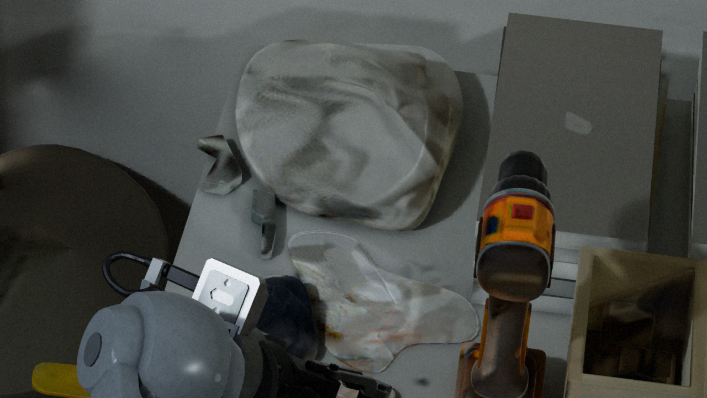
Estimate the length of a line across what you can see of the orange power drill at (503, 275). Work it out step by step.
True size: about 6.0 cm
Edge pixels: (473, 272), (550, 280)
Size in the image = sqrt((550 - 473)^2 + (280 - 272)^2) = 77 px
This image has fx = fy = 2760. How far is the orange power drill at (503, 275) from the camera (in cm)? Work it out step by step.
Distance from the camera = focal length * true size / size in the image = 2760 * 6.0 / 77 = 215.1 cm
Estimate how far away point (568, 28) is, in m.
2.612
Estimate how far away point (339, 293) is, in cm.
242.2
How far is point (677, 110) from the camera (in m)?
2.671
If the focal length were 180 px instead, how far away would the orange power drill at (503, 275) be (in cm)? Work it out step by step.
Distance from the camera = focal length * true size / size in the image = 180 * 6.0 / 77 = 14.0 cm
